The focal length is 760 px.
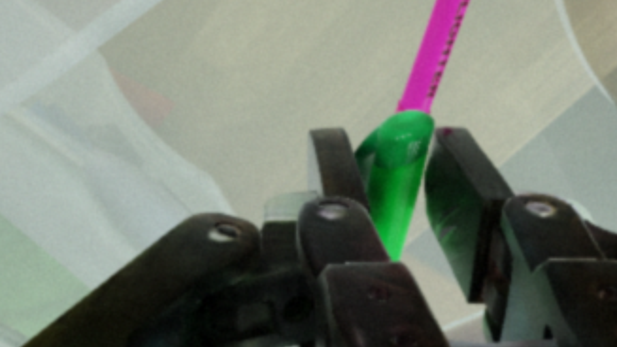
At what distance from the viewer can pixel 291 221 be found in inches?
5.24

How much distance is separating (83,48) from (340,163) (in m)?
0.059

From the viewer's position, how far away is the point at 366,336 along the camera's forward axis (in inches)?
3.52

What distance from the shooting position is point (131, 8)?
15.0cm

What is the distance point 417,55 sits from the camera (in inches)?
9.26

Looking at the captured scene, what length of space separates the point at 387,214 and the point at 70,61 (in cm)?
7.5

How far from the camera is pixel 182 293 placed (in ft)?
0.339

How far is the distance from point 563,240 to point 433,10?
12.2 centimetres

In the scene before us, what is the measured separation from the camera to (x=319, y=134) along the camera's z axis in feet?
0.531

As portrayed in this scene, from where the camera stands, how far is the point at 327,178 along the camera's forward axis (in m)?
0.144

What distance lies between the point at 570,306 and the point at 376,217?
0.072 meters

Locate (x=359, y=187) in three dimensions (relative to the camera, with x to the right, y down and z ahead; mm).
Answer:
(9, 3, 140)

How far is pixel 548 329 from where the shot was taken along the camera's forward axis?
0.106 meters

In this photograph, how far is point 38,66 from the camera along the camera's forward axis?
6.17 inches

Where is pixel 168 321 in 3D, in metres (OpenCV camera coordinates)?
(-0.019, 0.020, 0.102)

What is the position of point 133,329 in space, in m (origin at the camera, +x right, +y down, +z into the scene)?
(-0.022, 0.020, 0.095)
